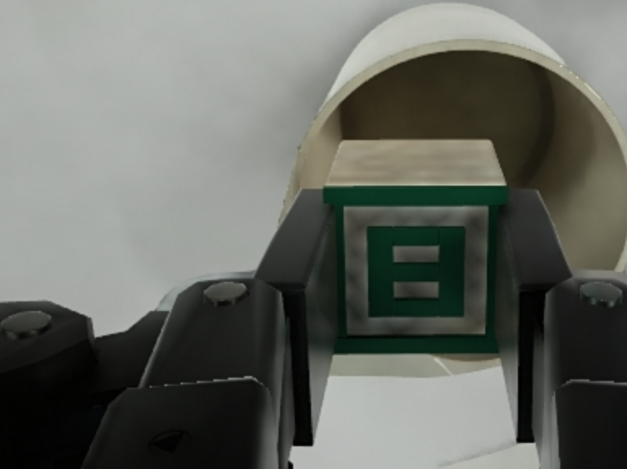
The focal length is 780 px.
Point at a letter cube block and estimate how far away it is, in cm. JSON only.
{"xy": [412, 279], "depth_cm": 12.0}
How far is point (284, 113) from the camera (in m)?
0.274
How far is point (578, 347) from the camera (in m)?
0.072
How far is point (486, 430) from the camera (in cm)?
30.8
